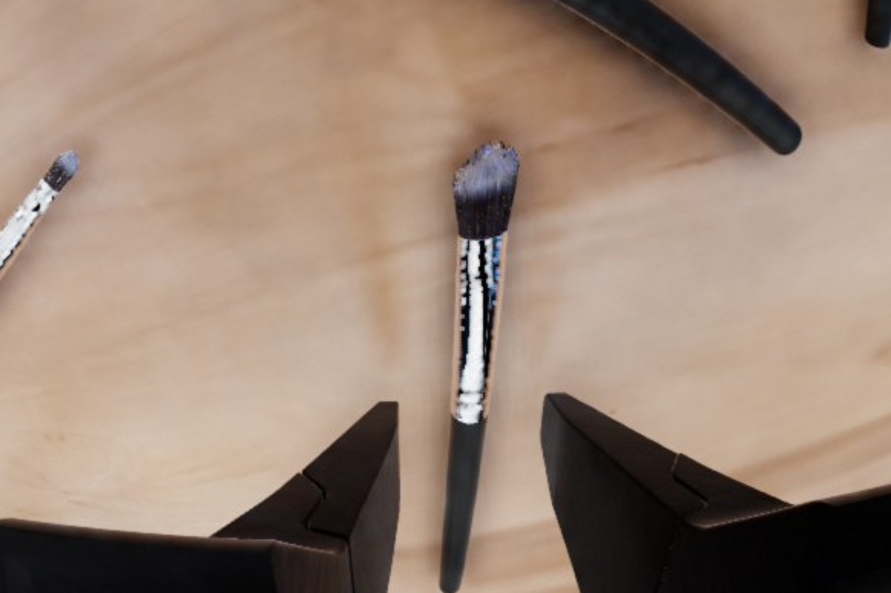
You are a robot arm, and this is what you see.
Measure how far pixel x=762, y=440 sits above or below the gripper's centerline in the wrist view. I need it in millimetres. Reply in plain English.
Aligning the fingers with pixel x=762, y=440, as seen in the wrist camera, takes a vertical move of 16 millimeters down.
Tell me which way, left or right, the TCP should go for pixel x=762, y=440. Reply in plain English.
From the hand's current position, pixel x=762, y=440 is to the right.
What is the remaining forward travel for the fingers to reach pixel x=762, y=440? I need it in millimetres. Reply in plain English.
The axial distance from the jaws to pixel x=762, y=440 is 17 millimeters.
